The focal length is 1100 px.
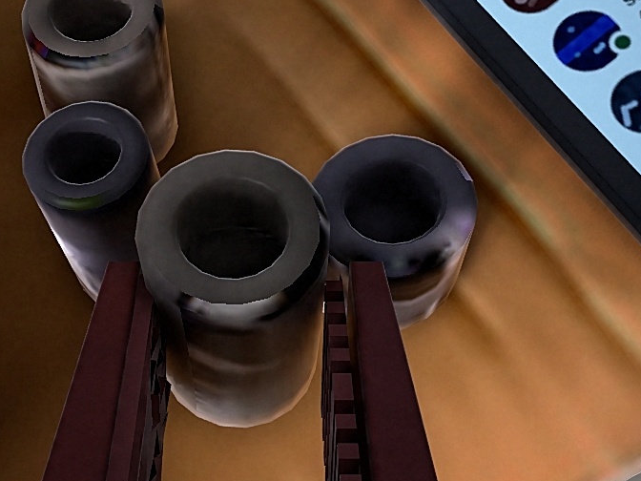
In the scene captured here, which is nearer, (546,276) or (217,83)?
(546,276)

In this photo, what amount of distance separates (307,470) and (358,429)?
0.05 m

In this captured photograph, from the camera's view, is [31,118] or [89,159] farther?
[31,118]

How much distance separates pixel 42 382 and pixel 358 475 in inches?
3.25

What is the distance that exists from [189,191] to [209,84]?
78mm

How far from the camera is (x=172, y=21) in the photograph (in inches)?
8.06

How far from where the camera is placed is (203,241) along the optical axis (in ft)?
0.44

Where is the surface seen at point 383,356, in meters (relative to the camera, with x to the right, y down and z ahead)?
(0.007, 0.012, 0.116)

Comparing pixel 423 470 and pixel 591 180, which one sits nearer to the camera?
pixel 423 470

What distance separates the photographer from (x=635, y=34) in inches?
6.69

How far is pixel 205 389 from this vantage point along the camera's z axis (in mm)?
139

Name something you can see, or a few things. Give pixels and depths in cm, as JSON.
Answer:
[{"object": "socket", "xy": [242, 353], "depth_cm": 12.7}]

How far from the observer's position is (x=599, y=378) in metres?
0.17

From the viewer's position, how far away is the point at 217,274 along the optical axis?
0.13 m

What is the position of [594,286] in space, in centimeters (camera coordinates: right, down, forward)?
(4.3, 0.7, 17.6)

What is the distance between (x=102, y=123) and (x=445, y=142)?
64 mm

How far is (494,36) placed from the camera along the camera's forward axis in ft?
0.58

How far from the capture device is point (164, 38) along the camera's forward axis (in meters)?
0.17
